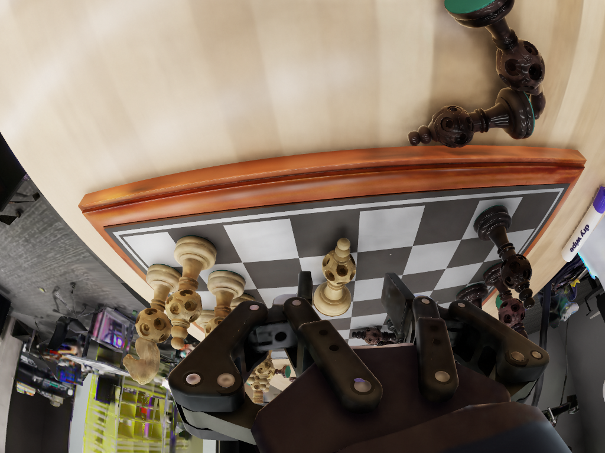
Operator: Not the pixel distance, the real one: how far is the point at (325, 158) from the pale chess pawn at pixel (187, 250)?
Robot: 3.9 inches.
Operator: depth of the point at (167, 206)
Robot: 5.7 inches.
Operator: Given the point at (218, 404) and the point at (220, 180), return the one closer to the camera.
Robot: The point at (218, 404).
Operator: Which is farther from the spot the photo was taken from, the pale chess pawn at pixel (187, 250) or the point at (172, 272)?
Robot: The point at (172, 272).
